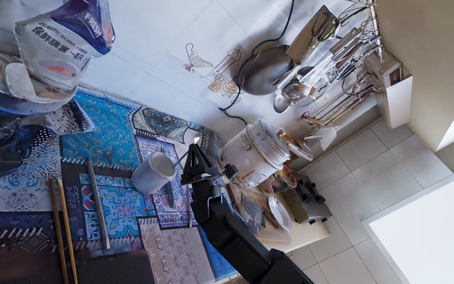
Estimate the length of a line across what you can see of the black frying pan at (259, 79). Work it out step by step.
Physical span ~ 21.0 cm
Edges: (239, 85), (292, 59)
Span in the image = sqrt((292 - 239)**2 + (85 - 59)**2) = 59 px
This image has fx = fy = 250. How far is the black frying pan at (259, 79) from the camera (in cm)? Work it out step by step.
Depth = focal length * physical span / span in the image = 250 * 21.0 / 59 = 89.0 cm
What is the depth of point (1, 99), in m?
0.484
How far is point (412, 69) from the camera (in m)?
1.028
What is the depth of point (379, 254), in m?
1.712
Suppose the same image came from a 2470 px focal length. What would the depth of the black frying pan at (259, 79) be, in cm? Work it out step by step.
Depth = focal length * physical span / span in the image = 2470 * 21.0 / 59 = 879.2 cm
